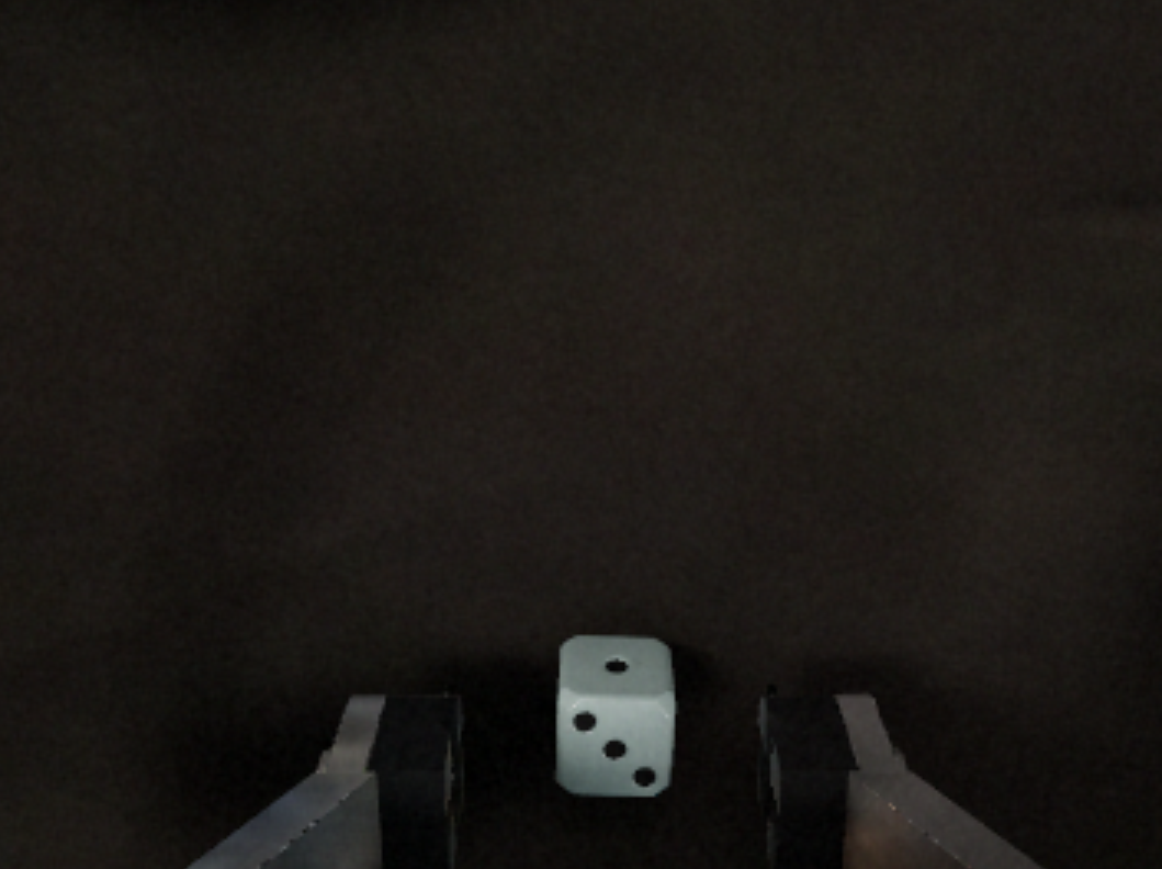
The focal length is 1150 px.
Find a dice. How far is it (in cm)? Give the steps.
Location: (590, 725)
Edges: (556, 715), (673, 715)
Size in the image = 673 - 556 = 117 px
Physical size ≈ 1.6 cm
Distance from the camera = focal length * physical size / size in the image = 1150 * 1.6 / 117 = 15.7 cm
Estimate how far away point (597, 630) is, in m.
0.17
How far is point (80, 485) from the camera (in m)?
0.16
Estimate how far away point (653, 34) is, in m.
0.14
